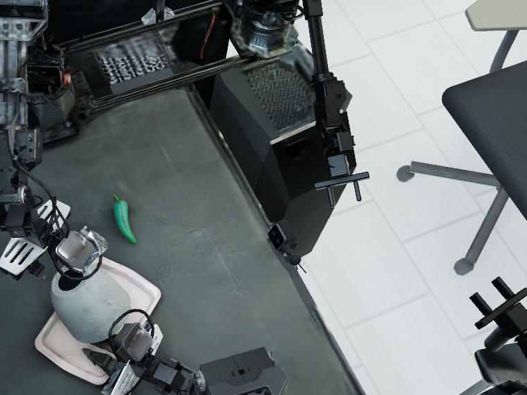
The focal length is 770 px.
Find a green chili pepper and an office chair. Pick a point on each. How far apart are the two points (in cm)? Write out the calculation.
Green chili pepper: pixel (122, 214), depth ≈ 149.5 cm
Office chair: pixel (489, 121), depth ≈ 209.8 cm
Gap across the image ≈ 99.6 cm
Depth gap = 209.8 − 149.5 = 60.3 cm
Total distance = √(gap across the image² + depth gap²) = √(99.6² + 60.3²) = 116.4 cm
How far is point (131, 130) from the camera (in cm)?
162.0
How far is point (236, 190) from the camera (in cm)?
156.8
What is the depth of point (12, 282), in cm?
144.2
